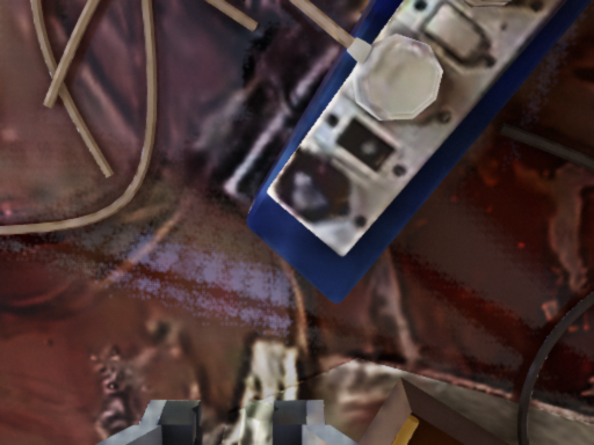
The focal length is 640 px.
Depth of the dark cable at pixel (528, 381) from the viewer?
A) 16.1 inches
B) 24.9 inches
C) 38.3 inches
A

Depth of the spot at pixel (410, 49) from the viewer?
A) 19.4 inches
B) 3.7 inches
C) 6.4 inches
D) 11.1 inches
D

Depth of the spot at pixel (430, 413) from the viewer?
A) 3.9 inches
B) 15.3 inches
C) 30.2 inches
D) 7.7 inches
B

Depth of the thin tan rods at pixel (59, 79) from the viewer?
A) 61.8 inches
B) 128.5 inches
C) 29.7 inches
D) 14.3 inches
D

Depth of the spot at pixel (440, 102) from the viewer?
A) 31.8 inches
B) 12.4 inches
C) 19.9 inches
B

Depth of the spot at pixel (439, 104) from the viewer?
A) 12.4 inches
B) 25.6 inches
A

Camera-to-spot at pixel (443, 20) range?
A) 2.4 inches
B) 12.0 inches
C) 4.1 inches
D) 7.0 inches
B

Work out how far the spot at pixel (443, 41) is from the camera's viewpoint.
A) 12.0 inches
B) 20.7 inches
A

